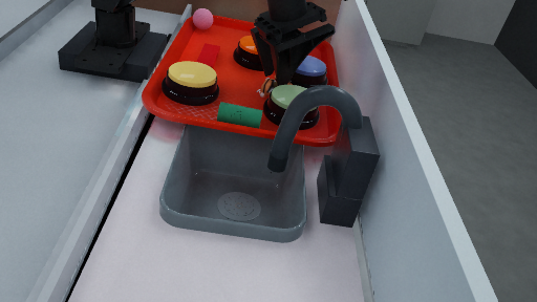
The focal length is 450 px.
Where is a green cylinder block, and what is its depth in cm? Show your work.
Position in the image: (243, 116)
Endpoints: (218, 111), (261, 119)
Size in pixels = √((261 - 218)² + (119 - 111)²) = 44 px
Physical size ≈ 5.9 cm
Distance from the camera = focal length × physical size / size in pixels = 450 × 5.9 / 44 = 60.3 cm
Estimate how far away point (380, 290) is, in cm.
44.0
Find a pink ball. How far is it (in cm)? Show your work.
Position in the image: (199, 17)
Endpoints: (202, 8), (202, 29)
Size in pixels = 29 - 8 = 21 px
Physical size ≈ 3.9 cm
Distance from the camera = focal length × physical size / size in pixels = 450 × 3.9 / 21 = 83.6 cm
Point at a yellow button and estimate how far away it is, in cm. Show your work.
Position in the image: (186, 87)
Endpoints: (161, 83), (217, 83)
Size in pixels = 217 - 161 = 56 px
Physical size ≈ 8.2 cm
Distance from the camera = focal length × physical size / size in pixels = 450 × 8.2 / 56 = 65.9 cm
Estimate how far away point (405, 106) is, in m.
0.478
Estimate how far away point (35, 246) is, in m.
0.438
